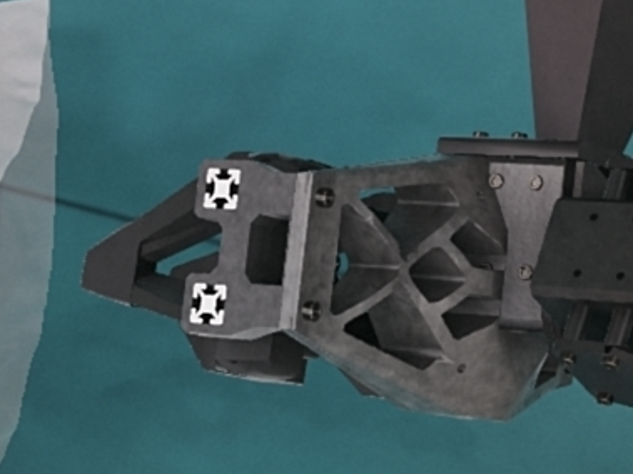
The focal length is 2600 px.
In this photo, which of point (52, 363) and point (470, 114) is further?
point (470, 114)

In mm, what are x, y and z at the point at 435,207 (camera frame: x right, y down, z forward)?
(31, -8, 689)

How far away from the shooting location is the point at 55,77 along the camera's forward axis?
39.07 inches

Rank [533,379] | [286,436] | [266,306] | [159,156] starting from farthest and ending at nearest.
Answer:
[159,156] → [286,436] → [533,379] → [266,306]

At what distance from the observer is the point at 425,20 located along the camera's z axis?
3.320ft

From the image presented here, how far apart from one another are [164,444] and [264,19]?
19.3cm

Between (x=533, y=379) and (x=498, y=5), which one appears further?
(x=498, y=5)

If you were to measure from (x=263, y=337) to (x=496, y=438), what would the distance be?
0.24 m

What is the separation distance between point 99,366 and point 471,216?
267mm

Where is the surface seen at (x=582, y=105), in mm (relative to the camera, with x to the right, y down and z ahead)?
(70, -34, 682)

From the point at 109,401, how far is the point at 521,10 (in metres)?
0.24

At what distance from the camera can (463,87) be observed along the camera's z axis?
0.99 meters

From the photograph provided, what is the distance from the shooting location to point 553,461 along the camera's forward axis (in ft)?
2.96

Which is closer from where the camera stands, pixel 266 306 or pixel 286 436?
pixel 266 306

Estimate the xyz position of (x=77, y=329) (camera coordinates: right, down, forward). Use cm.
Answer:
(-8.6, 3.3, 92.9)

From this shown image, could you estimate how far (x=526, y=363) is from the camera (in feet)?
2.30

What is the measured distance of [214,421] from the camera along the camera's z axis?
0.91 metres

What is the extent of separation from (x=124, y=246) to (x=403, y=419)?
0.655ft

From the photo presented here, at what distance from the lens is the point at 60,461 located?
89.9 centimetres

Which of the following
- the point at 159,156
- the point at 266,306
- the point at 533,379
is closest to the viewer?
the point at 266,306

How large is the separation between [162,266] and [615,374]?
1.054 feet

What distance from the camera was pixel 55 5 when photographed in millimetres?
1012

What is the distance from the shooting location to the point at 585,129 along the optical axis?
27.03 inches
